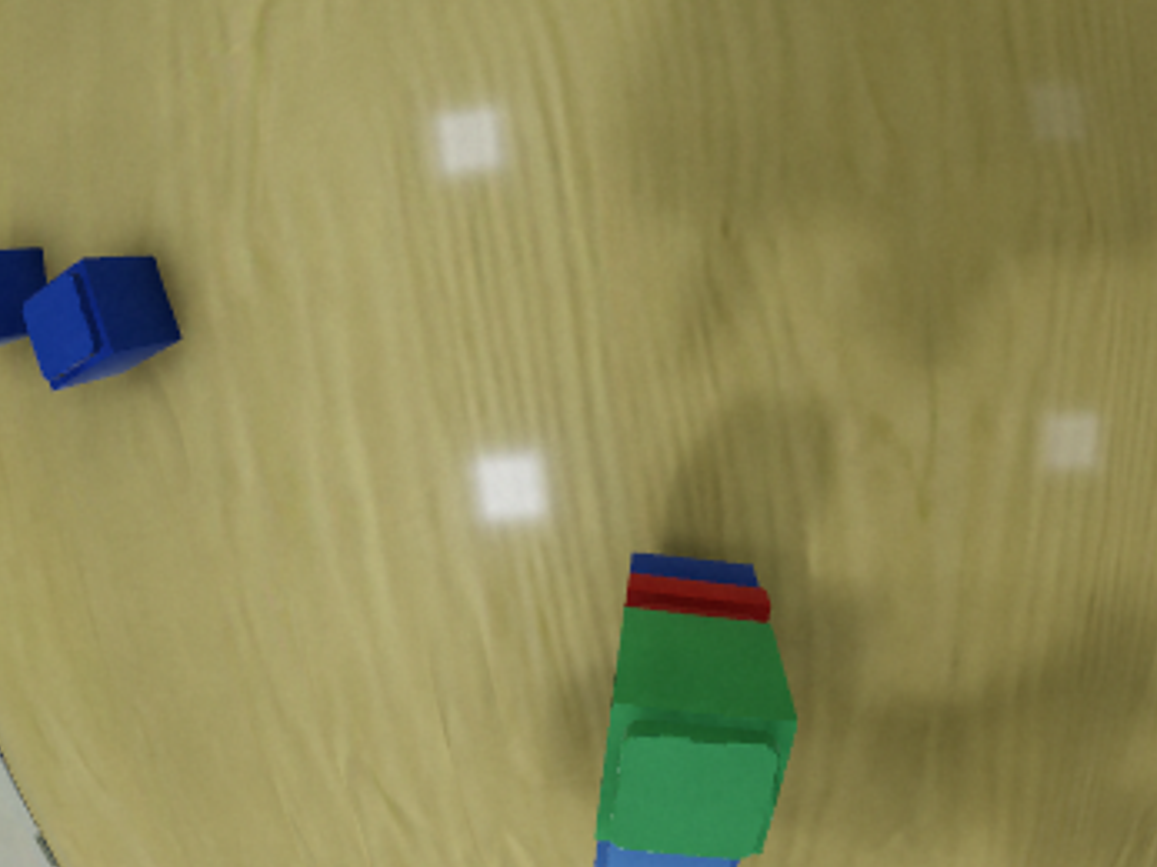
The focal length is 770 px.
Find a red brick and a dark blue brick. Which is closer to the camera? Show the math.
Red brick: at (718, 605), depth ≈ 16.5 cm
Dark blue brick: at (121, 315), depth ≈ 20.0 cm
Compare the depths: 16.5 < 20.0
Answer: red brick
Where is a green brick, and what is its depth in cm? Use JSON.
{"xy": [681, 755], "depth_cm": 12.0}
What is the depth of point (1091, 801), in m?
0.26
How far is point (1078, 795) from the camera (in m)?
0.26
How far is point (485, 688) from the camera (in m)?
0.26
